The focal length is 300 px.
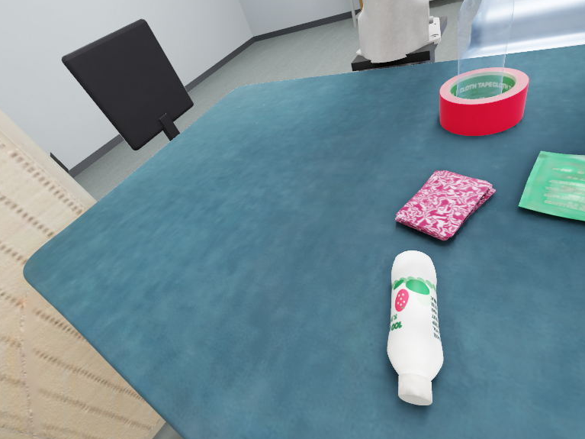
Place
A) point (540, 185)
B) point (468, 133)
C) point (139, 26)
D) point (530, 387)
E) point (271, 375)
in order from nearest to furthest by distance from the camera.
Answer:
point (530, 387)
point (271, 375)
point (540, 185)
point (468, 133)
point (139, 26)

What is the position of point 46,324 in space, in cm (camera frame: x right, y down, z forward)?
(-53.8, 22.7, 66.1)

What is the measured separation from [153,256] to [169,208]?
0.371 ft

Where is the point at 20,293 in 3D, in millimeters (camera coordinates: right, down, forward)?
(-551, 149, 612)

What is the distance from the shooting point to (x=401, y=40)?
59.9 centimetres

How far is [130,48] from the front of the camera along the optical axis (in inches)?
51.73

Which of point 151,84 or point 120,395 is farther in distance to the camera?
point 151,84

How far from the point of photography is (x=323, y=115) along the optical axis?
1.897 feet

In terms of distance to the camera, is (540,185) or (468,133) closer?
(540,185)

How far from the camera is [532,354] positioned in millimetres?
214

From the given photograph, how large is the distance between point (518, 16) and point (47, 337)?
1.200 meters

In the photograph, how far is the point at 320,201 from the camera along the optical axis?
40.4cm

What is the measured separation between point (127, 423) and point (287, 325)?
0.903m

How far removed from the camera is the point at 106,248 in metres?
0.501

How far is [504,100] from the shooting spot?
351 mm

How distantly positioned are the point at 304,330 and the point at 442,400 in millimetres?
120

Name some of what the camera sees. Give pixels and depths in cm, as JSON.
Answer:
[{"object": "small white bottle", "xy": [415, 299], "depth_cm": 23.2}, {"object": "clear bottle", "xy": [487, 5], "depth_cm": 30.9}, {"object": "red tape roll", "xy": [463, 120], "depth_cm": 38.4}, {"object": "green packet", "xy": [582, 191], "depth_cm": 27.7}]

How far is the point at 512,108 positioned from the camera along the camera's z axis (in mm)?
360
